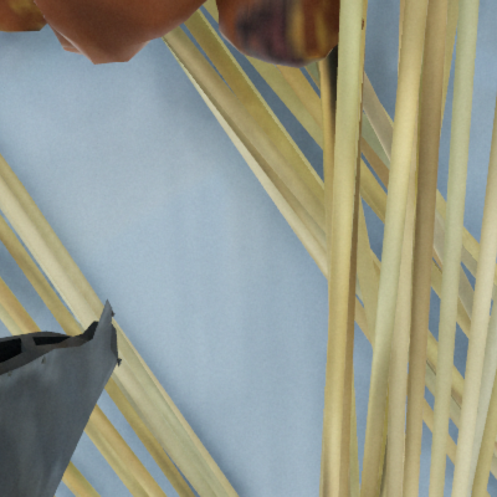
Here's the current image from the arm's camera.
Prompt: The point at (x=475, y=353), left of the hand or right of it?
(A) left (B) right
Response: B

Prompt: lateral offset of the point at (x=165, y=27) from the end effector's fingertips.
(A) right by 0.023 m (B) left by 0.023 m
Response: B

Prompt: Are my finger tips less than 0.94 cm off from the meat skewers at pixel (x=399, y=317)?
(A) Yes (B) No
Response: B

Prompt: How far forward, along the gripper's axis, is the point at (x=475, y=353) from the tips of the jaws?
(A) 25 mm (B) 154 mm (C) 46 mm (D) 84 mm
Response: A

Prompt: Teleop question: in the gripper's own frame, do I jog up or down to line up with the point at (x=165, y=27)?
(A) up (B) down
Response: A

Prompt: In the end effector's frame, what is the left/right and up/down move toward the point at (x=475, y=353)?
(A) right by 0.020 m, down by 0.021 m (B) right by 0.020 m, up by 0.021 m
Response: A

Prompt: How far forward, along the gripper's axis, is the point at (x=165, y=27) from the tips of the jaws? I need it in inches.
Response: 0.3 in

